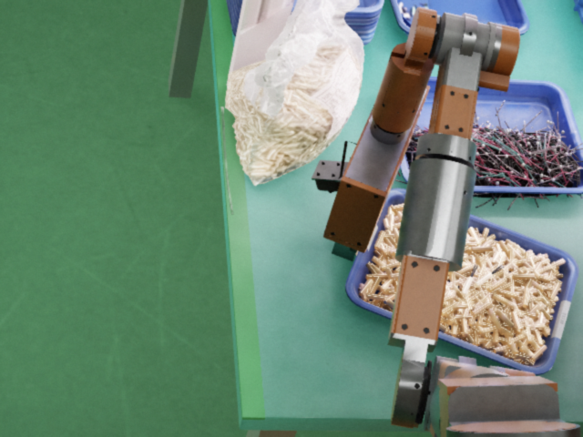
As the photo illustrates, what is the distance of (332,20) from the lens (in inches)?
58.25

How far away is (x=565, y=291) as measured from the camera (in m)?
1.450

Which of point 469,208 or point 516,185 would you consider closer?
point 469,208

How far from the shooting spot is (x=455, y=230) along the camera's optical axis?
1178mm

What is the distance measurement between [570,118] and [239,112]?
39.1 centimetres

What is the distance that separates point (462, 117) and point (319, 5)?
310 millimetres

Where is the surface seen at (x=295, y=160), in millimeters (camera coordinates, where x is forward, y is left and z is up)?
(1483, -4, 61)

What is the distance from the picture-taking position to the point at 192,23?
8.012 feet

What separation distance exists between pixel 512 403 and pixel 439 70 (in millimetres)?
476

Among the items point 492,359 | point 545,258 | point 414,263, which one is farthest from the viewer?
point 545,258

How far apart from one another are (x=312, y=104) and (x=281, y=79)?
7.3 centimetres

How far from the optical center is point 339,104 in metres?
1.452

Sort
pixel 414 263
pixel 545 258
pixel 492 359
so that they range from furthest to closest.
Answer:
pixel 545 258, pixel 492 359, pixel 414 263

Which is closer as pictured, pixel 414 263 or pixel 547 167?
pixel 414 263

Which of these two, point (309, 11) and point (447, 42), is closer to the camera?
point (447, 42)

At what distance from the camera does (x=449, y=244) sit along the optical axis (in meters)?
1.173

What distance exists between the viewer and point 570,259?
1.474m

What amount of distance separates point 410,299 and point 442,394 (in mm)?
282

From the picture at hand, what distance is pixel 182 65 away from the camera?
2.522 m

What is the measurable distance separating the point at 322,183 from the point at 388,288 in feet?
0.407

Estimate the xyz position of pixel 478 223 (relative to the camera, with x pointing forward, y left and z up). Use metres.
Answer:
(1.485, -0.197, -0.005)

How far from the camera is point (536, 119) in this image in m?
1.624

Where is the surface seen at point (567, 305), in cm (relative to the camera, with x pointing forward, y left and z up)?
(143.6, -28.1, -8.9)
